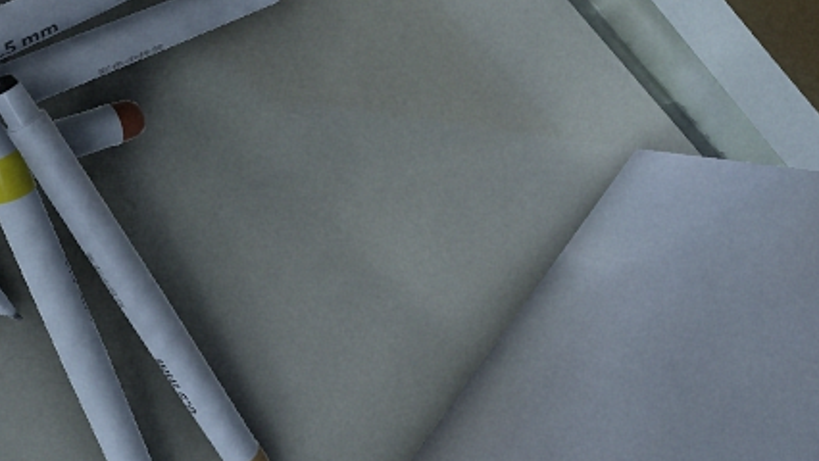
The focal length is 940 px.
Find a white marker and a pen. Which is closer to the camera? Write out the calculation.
White marker: at (97, 375), depth: about 21.5 cm
Pen: at (41, 133), depth: about 19.4 cm
Compare the depths: 19.4 < 21.5
Closer to the camera: pen
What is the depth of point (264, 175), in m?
0.239
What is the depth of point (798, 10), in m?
0.186
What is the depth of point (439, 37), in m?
0.248
